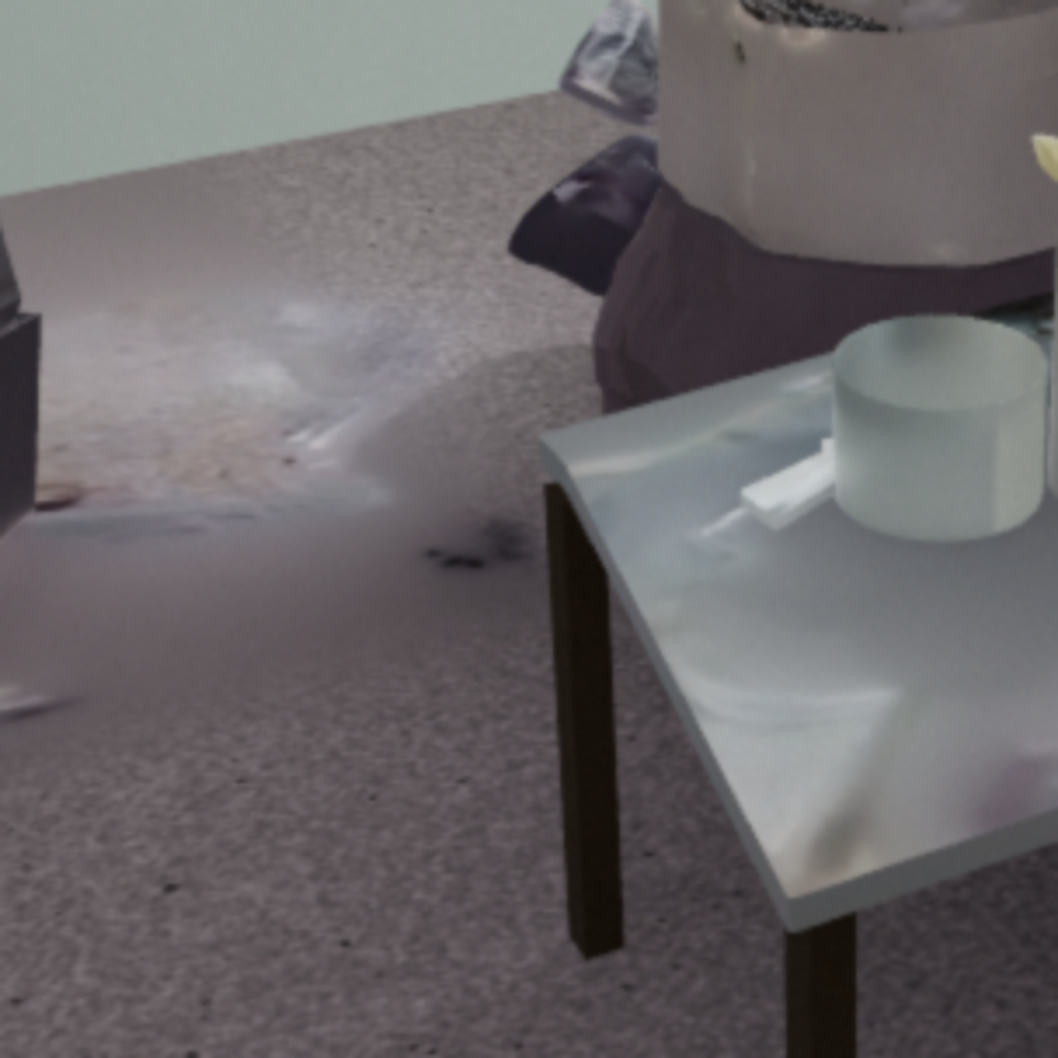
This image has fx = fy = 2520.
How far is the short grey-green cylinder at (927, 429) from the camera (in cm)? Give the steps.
Physical span ≈ 21.6 cm
Edges: (831, 429), (1044, 429)
Span in the image = 1044 − 831 = 213 px
Distance = focal length × physical span ÷ span in the image = 2520 × 21.6 ÷ 213 = 255.5 cm
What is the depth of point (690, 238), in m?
3.240
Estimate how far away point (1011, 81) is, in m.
3.048
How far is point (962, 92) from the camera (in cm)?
302.9
